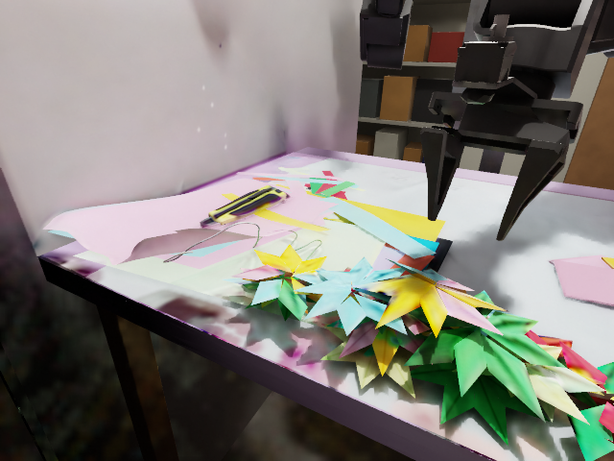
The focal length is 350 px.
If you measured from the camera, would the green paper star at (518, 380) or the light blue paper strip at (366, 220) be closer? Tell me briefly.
The green paper star is nearer.
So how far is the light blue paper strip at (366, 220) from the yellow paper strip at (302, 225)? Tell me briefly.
0.09 metres or so.
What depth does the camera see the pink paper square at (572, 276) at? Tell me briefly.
The camera is 0.37 metres from the pink paper square at (572, 276).
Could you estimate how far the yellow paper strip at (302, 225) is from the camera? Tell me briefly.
About 0.45 metres from the camera.
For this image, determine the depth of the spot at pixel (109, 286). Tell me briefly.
0.35 metres, roughly.
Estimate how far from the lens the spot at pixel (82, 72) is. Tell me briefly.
It's roughly 0.41 metres from the lens.
